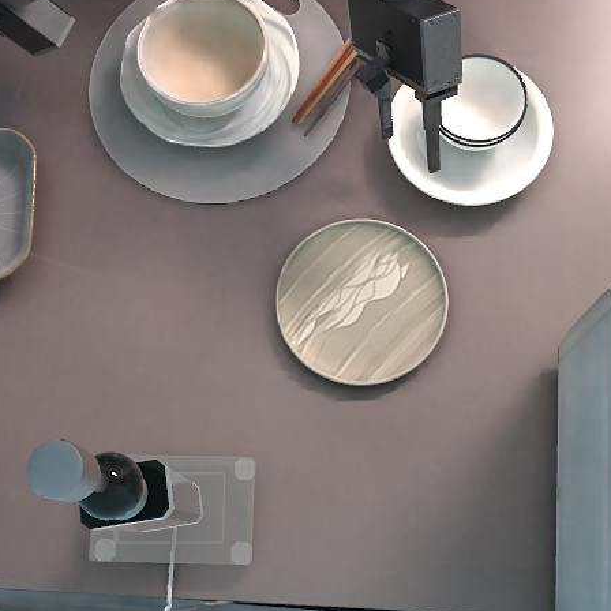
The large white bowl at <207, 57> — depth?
The camera is 117.4 centimeters from the large white bowl at <207, 57>.
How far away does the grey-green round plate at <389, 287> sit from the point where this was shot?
It's about 109.8 centimeters away.
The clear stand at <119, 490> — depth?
Roughly 72.9 centimeters from the viewpoint.
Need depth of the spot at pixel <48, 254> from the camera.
About 114.2 centimeters from the camera.
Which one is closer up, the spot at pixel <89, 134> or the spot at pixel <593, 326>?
That would be the spot at pixel <593, 326>.
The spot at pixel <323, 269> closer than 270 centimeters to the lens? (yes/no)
Yes
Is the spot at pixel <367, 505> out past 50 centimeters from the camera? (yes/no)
Yes
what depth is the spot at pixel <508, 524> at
The spot at pixel <508, 524> sits about 102.6 centimeters away.
